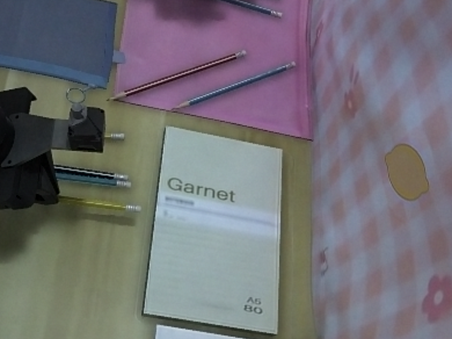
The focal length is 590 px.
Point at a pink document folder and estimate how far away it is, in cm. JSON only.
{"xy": [205, 34], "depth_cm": 71.1}
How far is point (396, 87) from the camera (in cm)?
52.2
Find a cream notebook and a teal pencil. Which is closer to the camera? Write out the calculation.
Cream notebook: pixel (198, 210), depth ≈ 60.8 cm
Teal pencil: pixel (278, 14), depth ≈ 74.6 cm
Comparison: 60.8 < 74.6
Closer to the camera: cream notebook
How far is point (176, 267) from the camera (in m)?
0.579
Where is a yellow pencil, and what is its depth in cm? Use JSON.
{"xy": [131, 208], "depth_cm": 56.6}
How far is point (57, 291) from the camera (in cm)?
55.3
